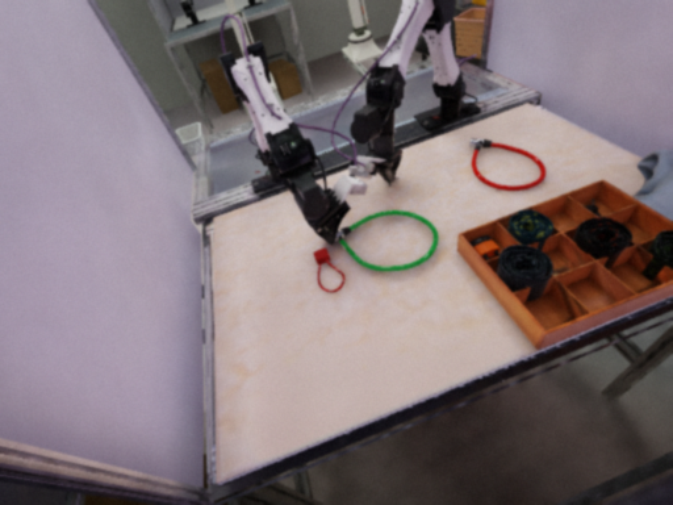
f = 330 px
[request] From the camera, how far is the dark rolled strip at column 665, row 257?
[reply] 56.7 centimeters.
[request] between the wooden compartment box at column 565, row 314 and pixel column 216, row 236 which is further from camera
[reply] Pixel column 216, row 236.
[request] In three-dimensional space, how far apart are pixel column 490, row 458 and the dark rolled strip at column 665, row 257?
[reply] 101.6 centimeters.
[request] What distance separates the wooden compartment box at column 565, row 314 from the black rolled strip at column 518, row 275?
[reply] 11.4 centimeters.
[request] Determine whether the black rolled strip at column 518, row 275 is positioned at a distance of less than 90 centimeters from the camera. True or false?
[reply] True.
